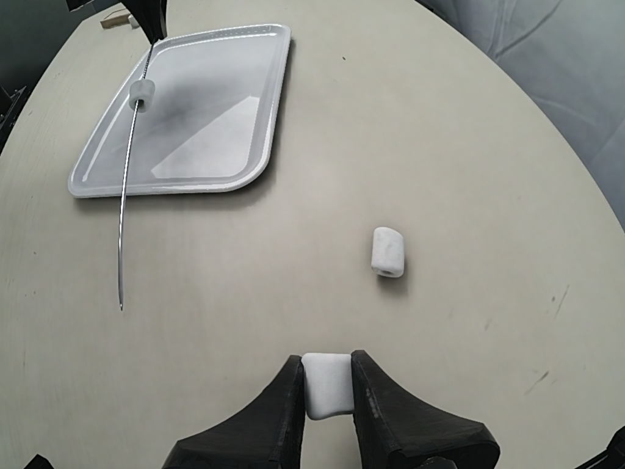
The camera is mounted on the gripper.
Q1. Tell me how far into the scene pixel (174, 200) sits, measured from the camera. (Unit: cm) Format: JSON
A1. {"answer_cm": 20.7}

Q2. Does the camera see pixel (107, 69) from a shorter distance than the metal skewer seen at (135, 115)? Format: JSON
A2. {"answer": false}

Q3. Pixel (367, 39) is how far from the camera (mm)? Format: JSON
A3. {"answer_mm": 305}

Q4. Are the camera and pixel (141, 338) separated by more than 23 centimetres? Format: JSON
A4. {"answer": false}

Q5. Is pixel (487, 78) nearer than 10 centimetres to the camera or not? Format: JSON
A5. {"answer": false}

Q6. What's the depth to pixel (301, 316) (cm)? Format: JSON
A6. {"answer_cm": 16.8}

